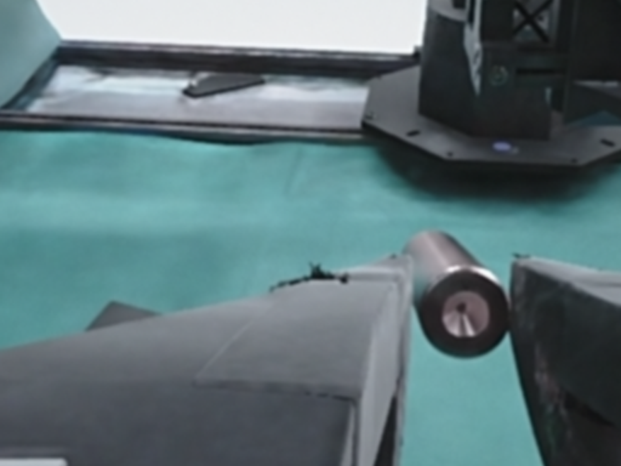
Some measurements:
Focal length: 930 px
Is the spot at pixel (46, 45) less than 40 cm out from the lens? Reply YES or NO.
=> NO
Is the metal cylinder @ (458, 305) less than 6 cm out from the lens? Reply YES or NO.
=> NO
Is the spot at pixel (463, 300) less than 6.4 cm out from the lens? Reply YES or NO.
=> NO
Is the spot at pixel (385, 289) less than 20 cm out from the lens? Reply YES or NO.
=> YES
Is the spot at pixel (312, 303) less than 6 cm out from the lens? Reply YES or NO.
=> NO
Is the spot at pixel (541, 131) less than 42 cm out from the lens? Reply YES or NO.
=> NO
